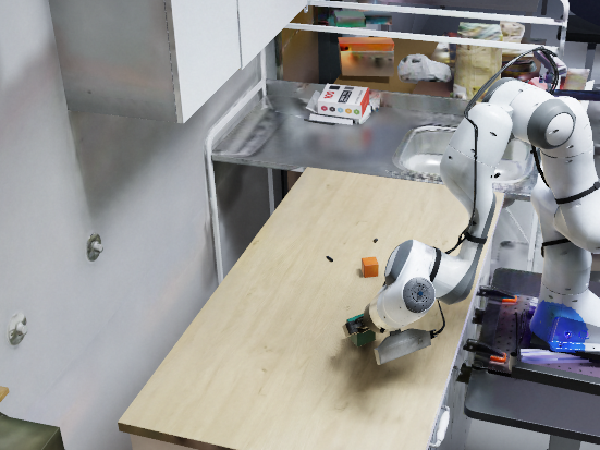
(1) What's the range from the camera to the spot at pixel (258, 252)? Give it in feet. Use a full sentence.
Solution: The estimated depth of the spot at pixel (258, 252) from the camera is 8.0 ft.
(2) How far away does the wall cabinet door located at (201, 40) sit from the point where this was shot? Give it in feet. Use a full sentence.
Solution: In this image, the depth of the wall cabinet door located at (201, 40) is roughly 6.9 ft.
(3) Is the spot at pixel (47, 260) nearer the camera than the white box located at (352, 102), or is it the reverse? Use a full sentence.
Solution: Between the white box located at (352, 102) and the spot at pixel (47, 260), the nearer to the camera turns out to be the spot at pixel (47, 260).
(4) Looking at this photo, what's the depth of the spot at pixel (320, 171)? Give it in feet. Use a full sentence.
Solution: The distance from the camera to the spot at pixel (320, 171) comes out to 9.3 ft.
